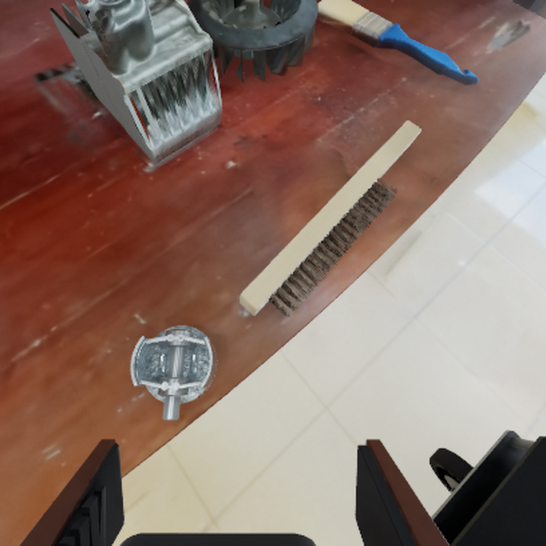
the dark grey cooling fan near [220, 14] L-R distance from jaws (cm; use signs: + is right) = -3.2
fingertips to the surface at [372, 178] along approach axis (cm) = 17.2
end effector lateral offset to the blue handled paint brush near [367, 27] (cm; positive means right) = 13.2
